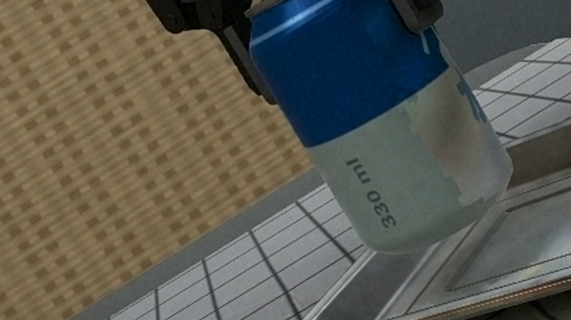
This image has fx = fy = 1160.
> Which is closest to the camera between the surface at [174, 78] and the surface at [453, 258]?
The surface at [453, 258].
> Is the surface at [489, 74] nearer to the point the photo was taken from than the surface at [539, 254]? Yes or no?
No.
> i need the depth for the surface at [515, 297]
38.4 cm.
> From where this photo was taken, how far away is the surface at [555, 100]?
67.6 cm.
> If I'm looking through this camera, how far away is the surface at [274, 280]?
64.9 cm.
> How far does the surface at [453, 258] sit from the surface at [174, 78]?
76.2 cm.
